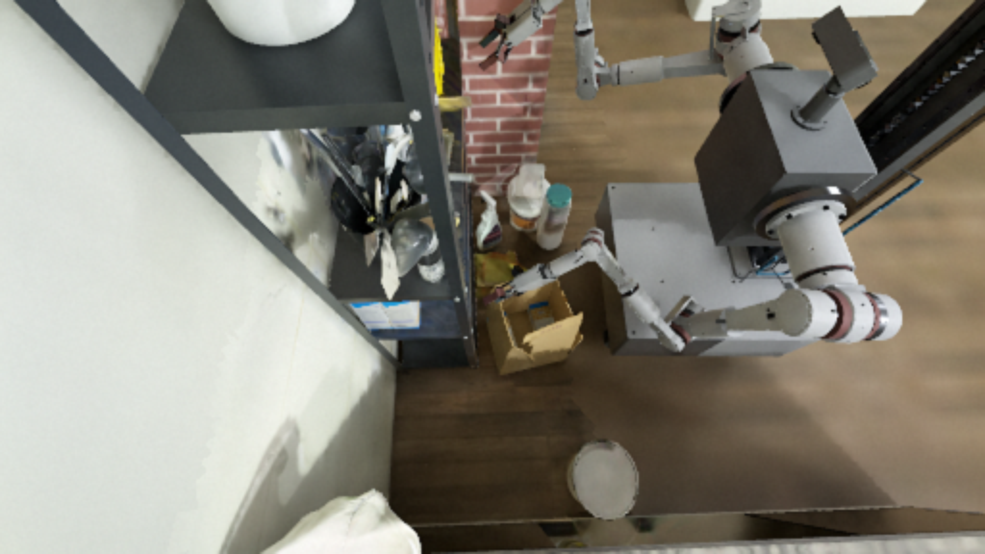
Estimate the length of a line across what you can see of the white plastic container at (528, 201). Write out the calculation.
True size ≈ 27.3 cm
Opposite edges: (517, 228), (534, 163)
Size in pixels = √((534 − 517)² + (228 − 163)²) = 67 px
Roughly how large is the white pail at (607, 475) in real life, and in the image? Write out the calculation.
True size ≈ 19.8 cm
Opposite edges: (580, 503), (628, 456)
Size in pixels = √((628 − 580)² + (503 − 456)²) = 67 px
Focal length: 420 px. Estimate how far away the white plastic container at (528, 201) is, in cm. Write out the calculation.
Distance = focal length × true size ÷ size in pixels = 420 × 27.3 ÷ 67 = 171.1 cm
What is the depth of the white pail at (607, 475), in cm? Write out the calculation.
Distance = focal length × true size ÷ size in pixels = 420 × 19.8 ÷ 67 = 124.1 cm
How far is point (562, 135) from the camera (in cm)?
205.8
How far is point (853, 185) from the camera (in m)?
0.80
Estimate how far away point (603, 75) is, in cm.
125.4
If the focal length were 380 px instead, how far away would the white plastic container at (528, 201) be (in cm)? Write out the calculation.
Distance = focal length × true size ÷ size in pixels = 380 × 27.3 ÷ 67 = 154.8 cm
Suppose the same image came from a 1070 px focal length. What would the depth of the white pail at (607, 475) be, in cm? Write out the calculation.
Distance = focal length × true size ÷ size in pixels = 1070 × 19.8 ÷ 67 = 316.2 cm
